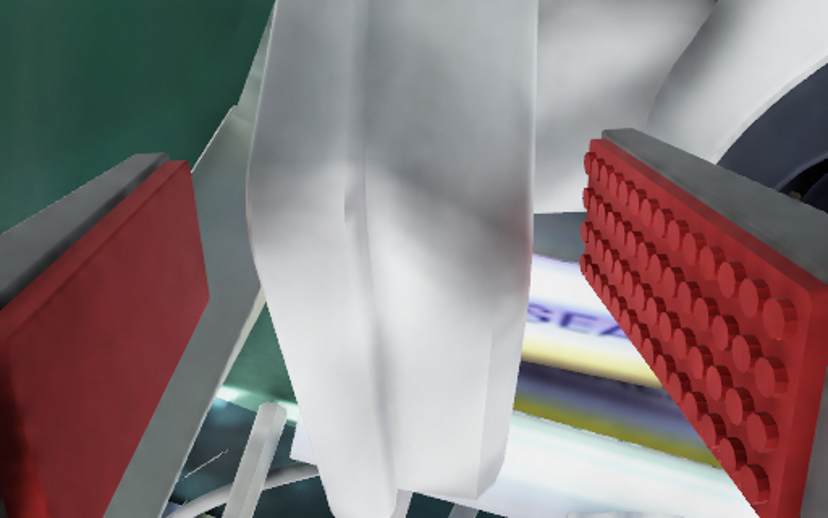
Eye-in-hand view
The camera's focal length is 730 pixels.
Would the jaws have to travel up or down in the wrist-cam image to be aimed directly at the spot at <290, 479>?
down
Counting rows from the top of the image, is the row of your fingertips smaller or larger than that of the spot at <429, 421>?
smaller
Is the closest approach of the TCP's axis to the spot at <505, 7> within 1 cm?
nope
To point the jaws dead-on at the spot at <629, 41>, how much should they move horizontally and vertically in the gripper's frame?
5 cm to the right and 2 cm up
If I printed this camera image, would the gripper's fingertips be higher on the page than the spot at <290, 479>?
yep
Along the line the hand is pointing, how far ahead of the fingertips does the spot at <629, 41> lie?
~5 cm
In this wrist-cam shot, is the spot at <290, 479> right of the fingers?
nope
